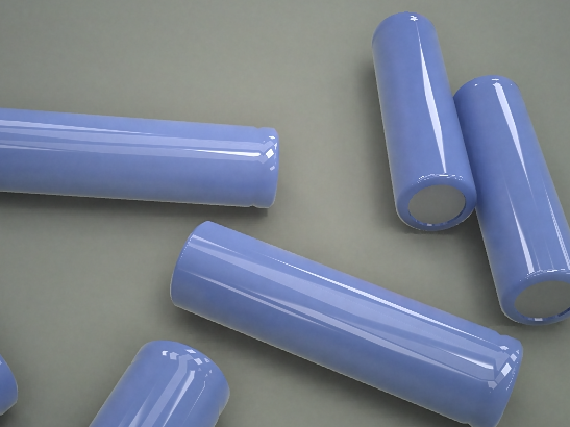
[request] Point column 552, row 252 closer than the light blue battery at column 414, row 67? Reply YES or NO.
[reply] YES
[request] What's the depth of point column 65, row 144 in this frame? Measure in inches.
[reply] 7.1 inches
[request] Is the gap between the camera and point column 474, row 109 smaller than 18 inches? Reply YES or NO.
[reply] YES
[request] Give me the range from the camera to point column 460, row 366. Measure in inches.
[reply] 6.0 inches
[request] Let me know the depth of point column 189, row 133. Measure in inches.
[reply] 7.3 inches
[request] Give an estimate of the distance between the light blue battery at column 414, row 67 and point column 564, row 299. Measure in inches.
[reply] 2.7 inches
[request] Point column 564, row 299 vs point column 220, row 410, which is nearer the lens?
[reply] point column 220, row 410
